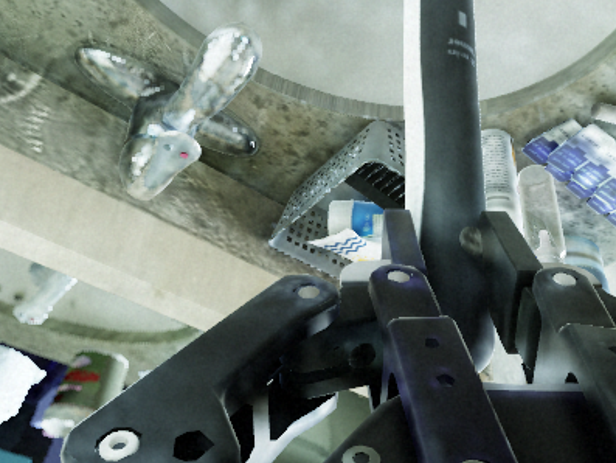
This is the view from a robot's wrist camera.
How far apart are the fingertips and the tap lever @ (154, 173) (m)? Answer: ~0.257 m
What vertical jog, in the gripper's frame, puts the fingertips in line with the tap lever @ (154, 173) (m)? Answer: down 0.051 m
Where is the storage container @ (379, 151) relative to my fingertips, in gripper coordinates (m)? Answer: left 0.002 m; down 0.059 m; forward 0.280 m
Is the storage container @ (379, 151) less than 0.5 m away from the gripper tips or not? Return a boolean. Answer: true
